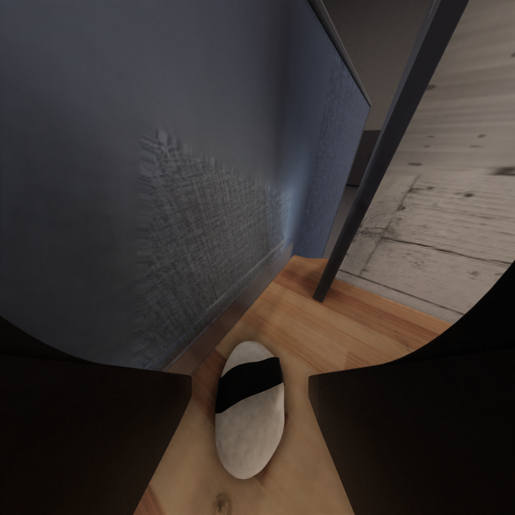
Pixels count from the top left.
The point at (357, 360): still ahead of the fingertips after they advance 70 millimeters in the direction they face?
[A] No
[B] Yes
A
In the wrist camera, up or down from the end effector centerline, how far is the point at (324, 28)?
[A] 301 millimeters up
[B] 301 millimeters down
A
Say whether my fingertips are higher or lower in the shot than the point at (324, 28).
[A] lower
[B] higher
A
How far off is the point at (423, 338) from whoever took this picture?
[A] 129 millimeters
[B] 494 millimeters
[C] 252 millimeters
A
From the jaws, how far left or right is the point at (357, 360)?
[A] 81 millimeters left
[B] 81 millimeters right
B
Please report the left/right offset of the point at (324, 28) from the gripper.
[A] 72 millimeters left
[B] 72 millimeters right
B
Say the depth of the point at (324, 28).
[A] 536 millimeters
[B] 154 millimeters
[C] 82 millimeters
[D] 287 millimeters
B
